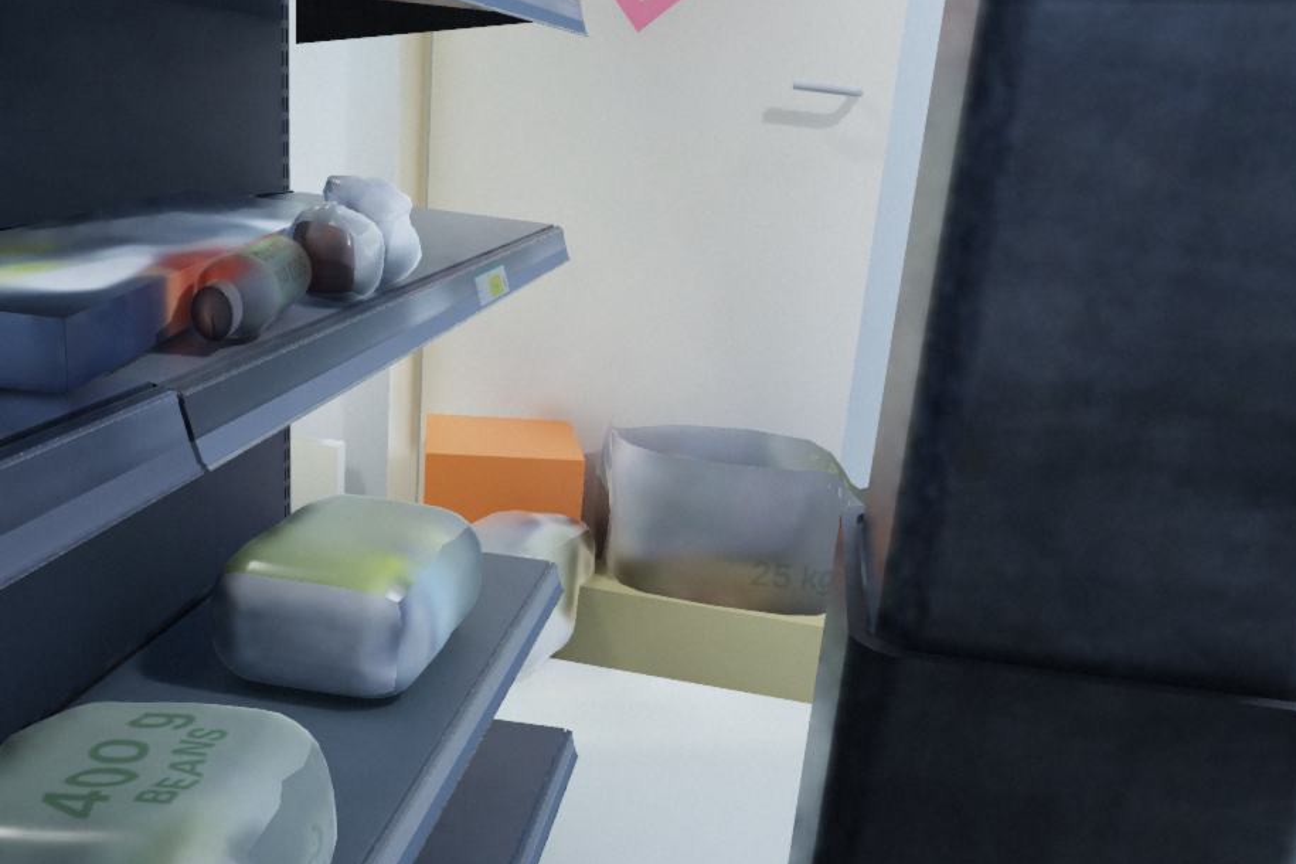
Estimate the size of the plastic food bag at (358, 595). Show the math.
True size ≈ 24.1 cm
Endpoints: (216, 575), (470, 611)
Size in the image = sqrt((470 - 216)^2 + (611 - 575)^2) = 257 px
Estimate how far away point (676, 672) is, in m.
2.177
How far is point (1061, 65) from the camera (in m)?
0.338
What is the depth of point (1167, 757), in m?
0.391
